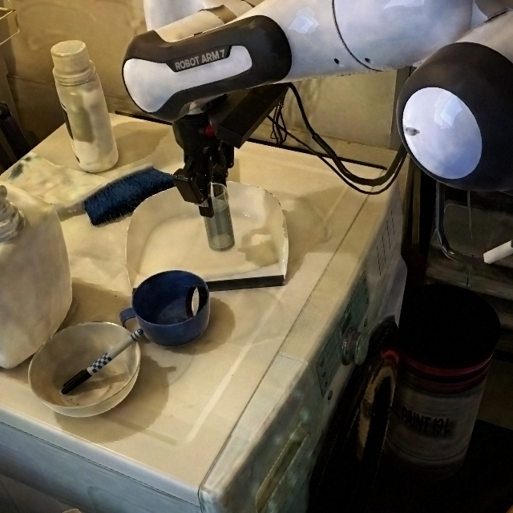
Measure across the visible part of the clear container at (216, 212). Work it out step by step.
Real size ~ 11.0 cm
Edges: (212, 182), (222, 252)
Size in the image = sqrt((222 - 212)**2 + (252 - 182)**2) = 71 px
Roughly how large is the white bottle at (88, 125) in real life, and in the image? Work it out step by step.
Real size ~ 16.1 cm
Edges: (78, 85), (101, 170)
Size in the image = sqrt((101 - 78)**2 + (170 - 85)**2) = 88 px
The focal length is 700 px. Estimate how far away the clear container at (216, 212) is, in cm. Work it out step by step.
Distance from the camera = focal length * real size / size in the image = 700 * 11.0 / 71 = 108.5 cm
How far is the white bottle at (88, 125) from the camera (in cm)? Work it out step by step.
Distance from the camera = focal length * real size / size in the image = 700 * 16.1 / 88 = 128.1 cm
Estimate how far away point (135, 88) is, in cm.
76.2
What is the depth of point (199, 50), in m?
0.673
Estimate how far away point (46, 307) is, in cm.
93.8
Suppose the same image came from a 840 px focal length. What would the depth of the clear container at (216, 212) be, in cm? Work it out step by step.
Distance from the camera = focal length * real size / size in the image = 840 * 11.0 / 71 = 130.1 cm
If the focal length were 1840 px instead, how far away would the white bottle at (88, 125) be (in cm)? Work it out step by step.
Distance from the camera = focal length * real size / size in the image = 1840 * 16.1 / 88 = 336.6 cm
